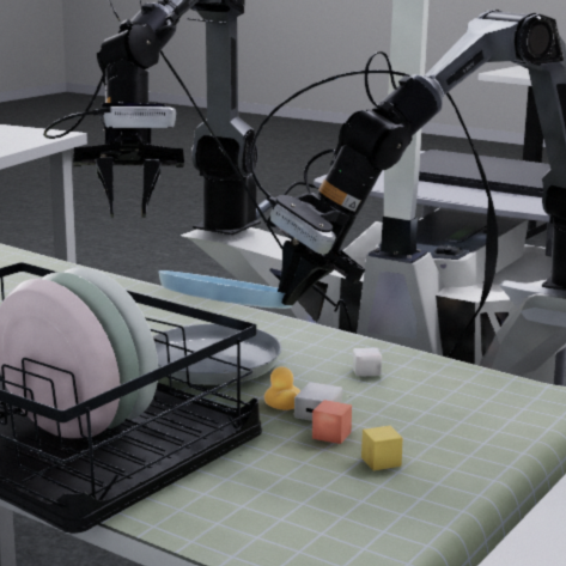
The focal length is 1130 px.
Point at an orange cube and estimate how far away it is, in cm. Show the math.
Location: (332, 419)
Endpoints: (332, 401), (332, 442)
Size in the image = 442 - 401 = 41 px
Actual size ≈ 4.8 cm
Depth = focal length × actual size / size in the image = 1130 × 4.8 / 41 = 132.3 cm
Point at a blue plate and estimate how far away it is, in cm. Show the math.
Location: (224, 291)
Endpoints: (160, 279), (282, 299)
Size in the image = √((282 - 160)² + (299 - 279)²) = 124 px
Actual size ≈ 15.6 cm
Depth = focal length × actual size / size in the image = 1130 × 15.6 / 124 = 142.2 cm
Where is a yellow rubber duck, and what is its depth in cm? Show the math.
Location: (284, 383)
Endpoints: (277, 409), (289, 369)
Size in the image = √((289 - 277)² + (409 - 369)²) = 42 px
Actual size ≈ 5.0 cm
Depth = focal length × actual size / size in the image = 1130 × 5.0 / 42 = 134.5 cm
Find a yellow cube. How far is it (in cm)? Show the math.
Location: (382, 438)
Endpoints: (382, 425), (382, 468)
Size in the image = 468 - 425 = 43 px
Actual size ≈ 4.8 cm
Depth = focal length × actual size / size in the image = 1130 × 4.8 / 43 = 126.1 cm
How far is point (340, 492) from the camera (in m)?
1.168
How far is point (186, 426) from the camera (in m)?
1.228
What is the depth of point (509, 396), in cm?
142.2
